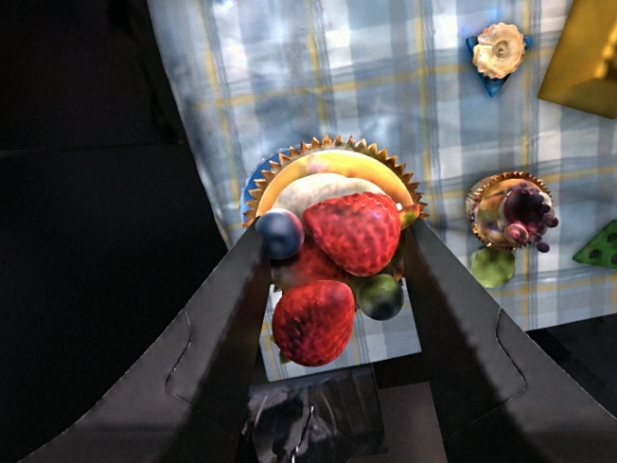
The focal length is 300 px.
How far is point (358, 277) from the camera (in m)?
0.091
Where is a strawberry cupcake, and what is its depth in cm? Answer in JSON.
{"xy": [347, 189], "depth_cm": 8.6}
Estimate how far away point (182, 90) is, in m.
0.263
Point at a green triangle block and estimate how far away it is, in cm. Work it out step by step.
Position in the image: (606, 247)
Edge pixels: (600, 266), (607, 224)
Size in pixels = sqrt((607 - 600)**2 + (266 - 224)**2) = 43 px
True size ~ 4.1 cm
Depth = focal length * true size / size in pixels = 300 * 4.1 / 43 = 28.6 cm
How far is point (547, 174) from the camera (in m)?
0.278
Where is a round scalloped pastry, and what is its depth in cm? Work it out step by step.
Position in the image: (492, 46)
Edge pixels: (473, 50), (524, 50)
Size in pixels = 524 - 473 = 51 px
True size ~ 4.1 cm
Depth = focal length * true size / size in pixels = 300 * 4.1 / 51 = 24.1 cm
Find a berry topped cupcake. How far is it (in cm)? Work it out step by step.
Position in the image: (494, 221)
Edge pixels: (511, 250), (513, 172)
Size in pixels = sqrt((513 - 511)**2 + (250 - 172)**2) = 78 px
True size ~ 6.8 cm
Depth = focal length * true size / size in pixels = 300 * 6.8 / 78 = 26.2 cm
